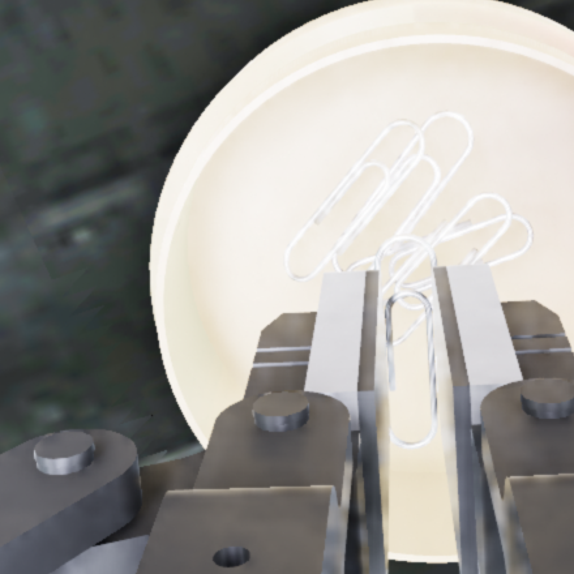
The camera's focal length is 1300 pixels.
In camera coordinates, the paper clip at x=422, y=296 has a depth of 6.2 inches.
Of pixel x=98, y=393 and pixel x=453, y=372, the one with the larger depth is pixel x=98, y=393.
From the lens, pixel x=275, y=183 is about 7.3 inches away.
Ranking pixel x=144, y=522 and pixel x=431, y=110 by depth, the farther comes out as pixel x=431, y=110.
